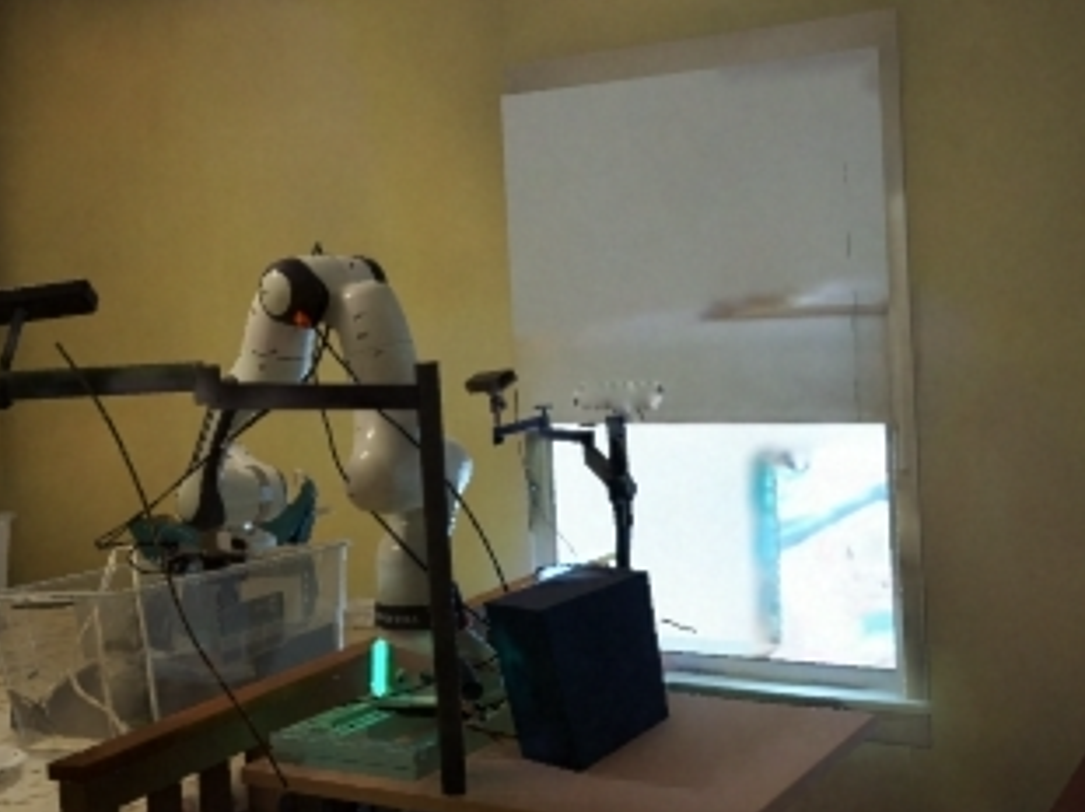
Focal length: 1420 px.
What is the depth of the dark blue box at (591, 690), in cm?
197.4
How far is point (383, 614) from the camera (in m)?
2.133
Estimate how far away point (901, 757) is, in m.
3.037
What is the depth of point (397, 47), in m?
3.585
